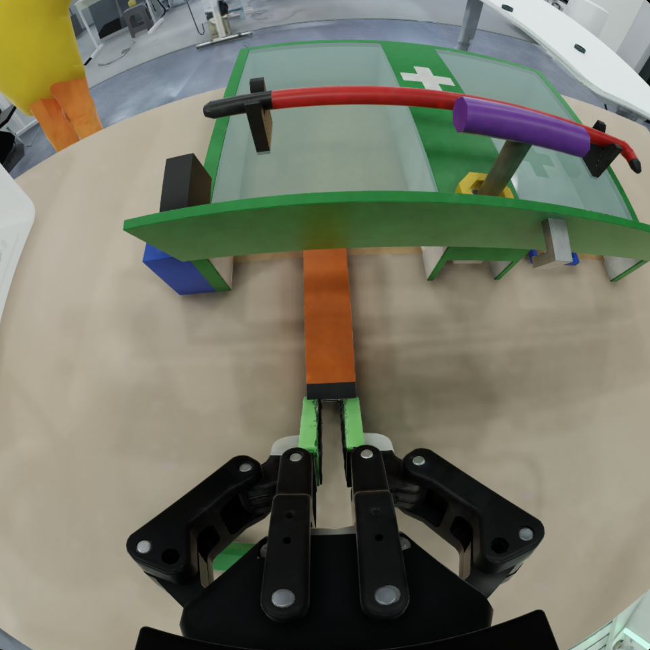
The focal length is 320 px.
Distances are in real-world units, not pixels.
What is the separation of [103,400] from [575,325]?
338 millimetres

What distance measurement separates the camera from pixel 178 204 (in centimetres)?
9.9

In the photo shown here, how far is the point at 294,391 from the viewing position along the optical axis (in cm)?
17.5

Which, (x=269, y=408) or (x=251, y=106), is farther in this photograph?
(x=269, y=408)

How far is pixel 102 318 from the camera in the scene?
7.54 inches

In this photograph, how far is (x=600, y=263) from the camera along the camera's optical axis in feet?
0.64

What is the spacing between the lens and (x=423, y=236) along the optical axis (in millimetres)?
126

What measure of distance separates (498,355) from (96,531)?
0.30m

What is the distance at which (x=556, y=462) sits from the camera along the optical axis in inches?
6.10

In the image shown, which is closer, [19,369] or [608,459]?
[608,459]

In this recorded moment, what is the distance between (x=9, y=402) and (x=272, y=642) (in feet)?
0.96

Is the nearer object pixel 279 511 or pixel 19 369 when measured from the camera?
pixel 279 511

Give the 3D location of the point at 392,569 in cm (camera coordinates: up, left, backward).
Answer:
(-6.2, -1.7, -6.2)

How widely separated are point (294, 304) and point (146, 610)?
243mm

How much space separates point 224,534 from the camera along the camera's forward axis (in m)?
0.09

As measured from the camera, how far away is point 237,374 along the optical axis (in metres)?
0.18

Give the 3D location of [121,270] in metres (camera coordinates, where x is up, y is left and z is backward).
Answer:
(0.041, 0.154, -0.202)
